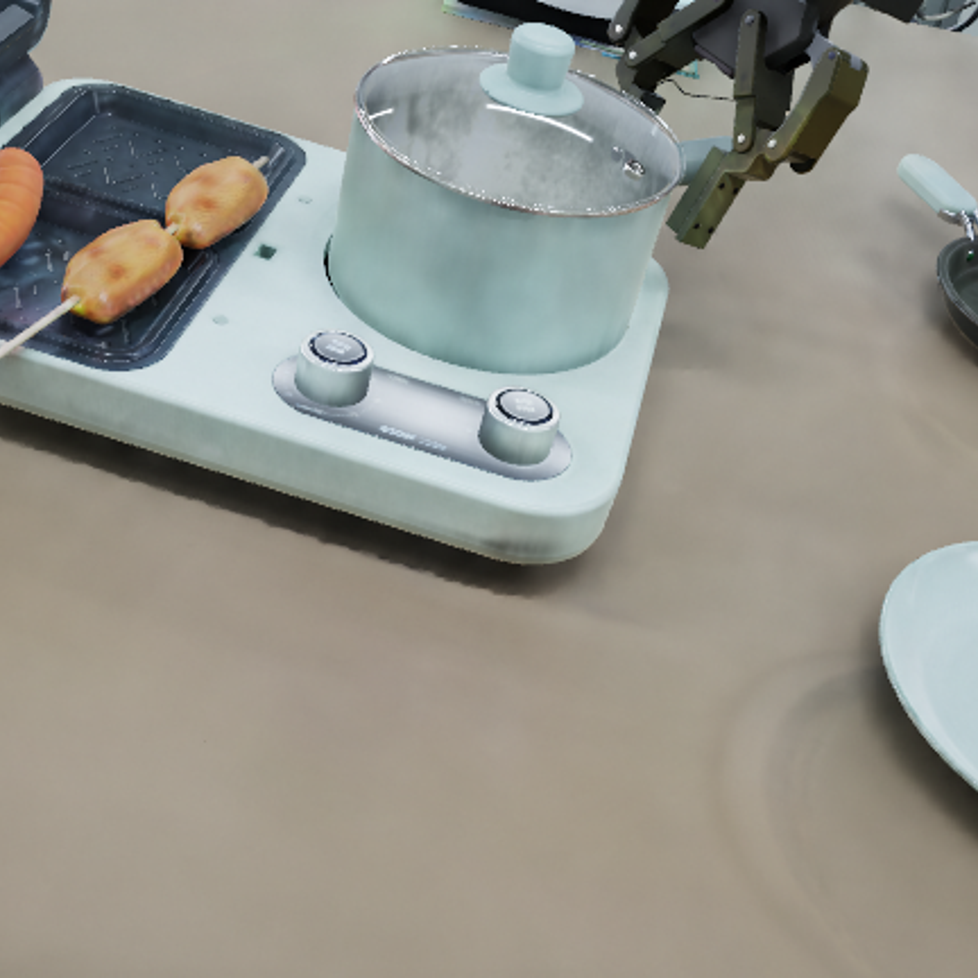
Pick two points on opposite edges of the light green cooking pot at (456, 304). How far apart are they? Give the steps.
Real span ≈ 14.8 cm
Edge pixels: (337, 210), (635, 301)
Span in pixels = √((635 - 337)² + (301 - 210)²) = 312 px
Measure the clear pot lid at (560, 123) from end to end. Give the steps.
Real span ≈ 15.6 cm
Edge pixels: (369, 69), (685, 159)
Span in pixels = √((685 - 369)² + (159 - 69)²) = 329 px
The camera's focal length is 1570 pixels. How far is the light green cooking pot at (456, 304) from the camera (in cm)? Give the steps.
Depth = focal length · real span / span in pixels = 1570 · 14.8 / 312 = 74.5 cm
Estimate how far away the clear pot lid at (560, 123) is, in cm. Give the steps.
Depth = focal length · real span / span in pixels = 1570 · 15.6 / 329 = 74.4 cm
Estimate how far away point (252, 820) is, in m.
0.572
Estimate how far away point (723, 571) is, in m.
0.741
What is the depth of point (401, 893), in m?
0.562
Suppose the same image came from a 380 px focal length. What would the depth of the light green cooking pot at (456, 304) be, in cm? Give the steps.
Depth = focal length · real span / span in pixels = 380 · 14.8 / 312 = 18.0 cm
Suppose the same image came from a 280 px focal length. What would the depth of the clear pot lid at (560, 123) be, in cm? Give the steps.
Depth = focal length · real span / span in pixels = 280 · 15.6 / 329 = 13.3 cm
